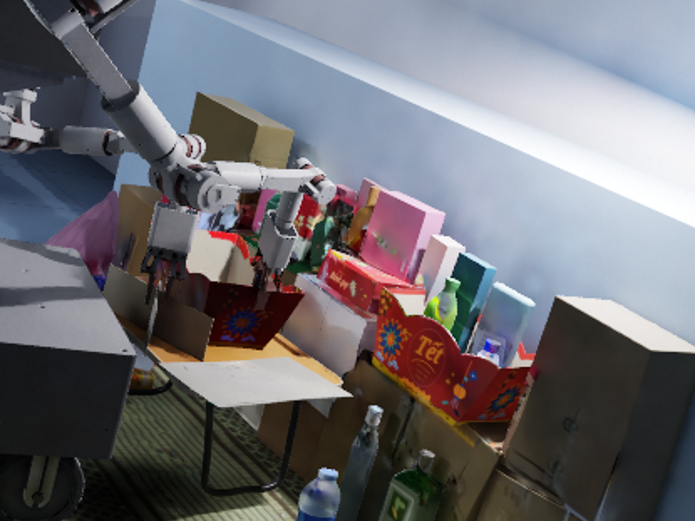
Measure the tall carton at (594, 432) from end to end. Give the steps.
Physical size ≈ 37.5 cm
Edges: (567, 510), (636, 315)
Size in the image = √((636 - 567)² + (510 - 315)²) = 207 px
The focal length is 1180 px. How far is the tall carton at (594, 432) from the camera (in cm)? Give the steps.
Distance = focal length × physical size / size in the image = 1180 × 37.5 / 207 = 213.8 cm
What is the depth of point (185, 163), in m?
1.899
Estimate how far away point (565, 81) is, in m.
3.019
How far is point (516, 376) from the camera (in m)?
2.259
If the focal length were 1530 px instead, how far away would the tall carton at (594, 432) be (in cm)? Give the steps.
Distance = focal length × physical size / size in the image = 1530 × 37.5 / 207 = 277.2 cm
